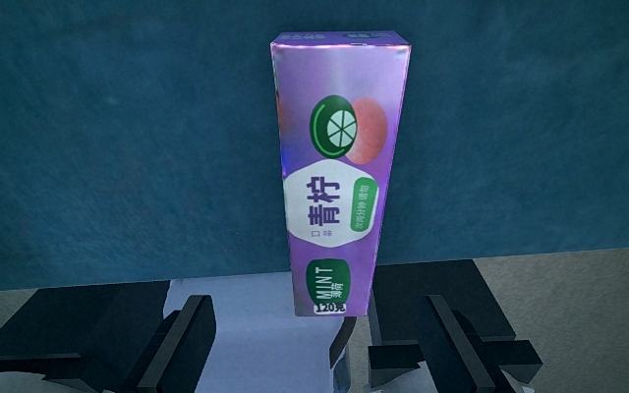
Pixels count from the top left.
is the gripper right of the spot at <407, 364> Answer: No
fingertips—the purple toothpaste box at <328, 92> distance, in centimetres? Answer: About 8.8 centimetres from the purple toothpaste box at <328, 92>.
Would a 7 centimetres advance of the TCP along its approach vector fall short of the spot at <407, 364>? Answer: Yes
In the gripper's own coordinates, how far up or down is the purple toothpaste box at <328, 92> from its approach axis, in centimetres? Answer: In the tool frame, the vertical correction needed to align with the purple toothpaste box at <328, 92> is 8.1 centimetres up.
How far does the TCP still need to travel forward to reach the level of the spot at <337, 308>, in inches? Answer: Roughly 2.7 inches.
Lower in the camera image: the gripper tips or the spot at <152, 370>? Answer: The spot at <152, 370> is lower in the camera image.
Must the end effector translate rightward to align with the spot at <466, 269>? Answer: Yes
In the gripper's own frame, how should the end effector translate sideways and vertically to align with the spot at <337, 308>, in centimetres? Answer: The alignment correction needed for the spot at <337, 308> in the gripper's own frame is 1.6 centimetres right and 6.9 centimetres down.
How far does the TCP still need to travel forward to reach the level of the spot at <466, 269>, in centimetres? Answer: Around 21.4 centimetres forward.
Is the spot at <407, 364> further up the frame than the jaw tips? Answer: No.
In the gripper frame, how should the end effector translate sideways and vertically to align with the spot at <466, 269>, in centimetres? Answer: The sideways and vertical offset from the gripper's axis to the spot at <466, 269> is 19.9 centimetres right and 14.5 centimetres down.
